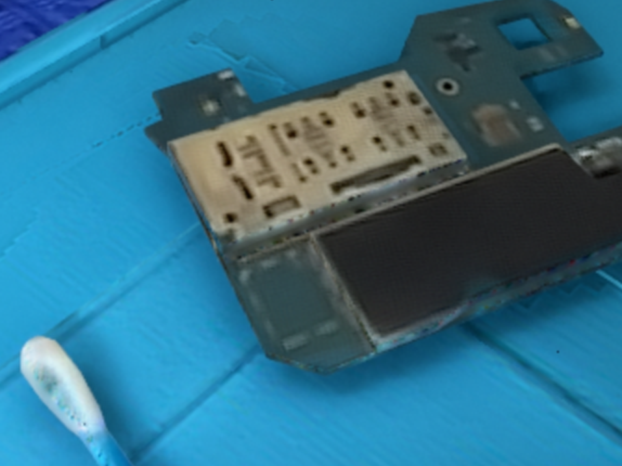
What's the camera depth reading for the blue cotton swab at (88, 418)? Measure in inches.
5.0 inches
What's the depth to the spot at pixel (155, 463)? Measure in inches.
5.1 inches
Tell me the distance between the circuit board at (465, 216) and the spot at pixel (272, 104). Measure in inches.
1.2 inches
